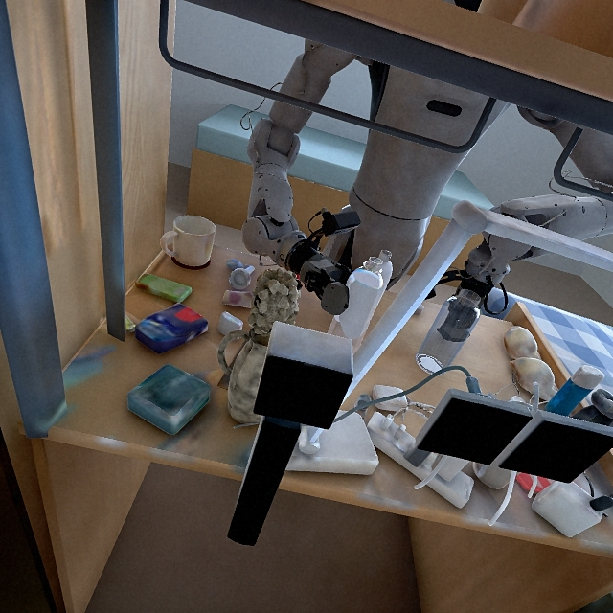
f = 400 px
Who is nearer to the camera, the point at (119, 151) or the dark teal box located at (182, 397)?
Answer:
the point at (119, 151)
The clear bottle located at (452, 316): less than 2000 mm from camera? (yes/no)
Answer:
yes
Which one's nearer, the white desk lamp located at (392, 321) or the white charger located at (569, 502)?
Answer:
the white desk lamp
Which of the point at (558, 522) and the point at (341, 556) is at the greater distance from the camera?
Answer:
the point at (341, 556)
The white desk lamp located at (392, 321) from the dark teal box located at (182, 397), distance?
Answer:
311 mm
What is the distance between the camera and the point at (123, 396)?
Answer:
563 mm
